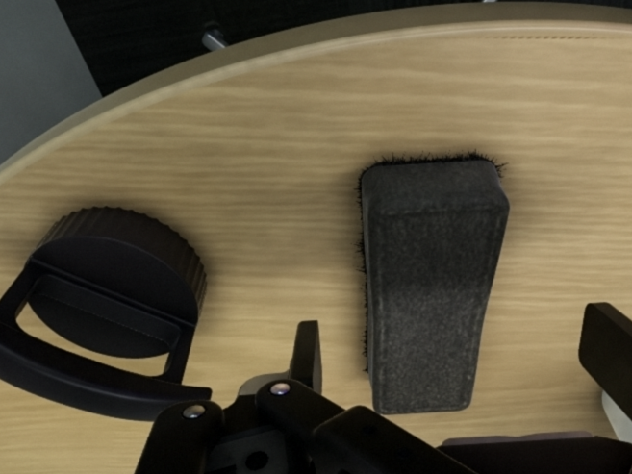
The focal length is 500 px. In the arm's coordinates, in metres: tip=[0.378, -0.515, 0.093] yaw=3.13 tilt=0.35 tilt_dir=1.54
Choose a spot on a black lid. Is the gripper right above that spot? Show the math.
Black lid: pixel (75, 276)
Spot straight below the gripper: (432, 274)
Error right in the image ~ -0.137 m
Error up in the image ~ 0.003 m
Image right, in the arm's axes = (cos(yaw), sin(yaw)) = (cos(3.13), sin(3.13)) = (-1.000, 0.012)
Image up, in the arm's axes = (-sin(yaw), cos(yaw)) = (-0.012, -1.000)
Move = error right * image right + error up * image up = -0.137 * (-1.000, 0.012) + 0.003 * (-0.012, -1.000) = (0.137, -0.005) m
Goal = tip + move = (0.378, -0.515) + (0.137, -0.005) = (0.515, -0.520) m
Distance to move = sqrt(0.137**2 + (-0.005)**2) = 0.137 m
Lined up (within 0.02 m)? 0.137 >= 0.02, so no
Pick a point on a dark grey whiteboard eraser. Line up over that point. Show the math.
Dark grey whiteboard eraser: pixel (426, 206)
Spot straight below the gripper: (432, 274)
Error right in the image ~ -0.004 m
Error up in the image ~ 0.031 m
Image right, in the arm's axes = (cos(yaw), sin(yaw)) = (cos(3.13), sin(3.13)) = (-1.000, 0.012)
Image up, in the arm's axes = (-sin(yaw), cos(yaw)) = (-0.012, -1.000)
Move = error right * image right + error up * image up = -0.004 * (-1.000, 0.012) + 0.031 * (-0.012, -1.000) = (0.004, -0.031) m
Goal = tip + move = (0.378, -0.515) + (0.004, -0.031) = (0.382, -0.546) m
Distance to move = sqrt(0.004**2 + (-0.031)**2) = 0.031 m
Already lined up (within 0.02 m)? 0.031 >= 0.02, so no
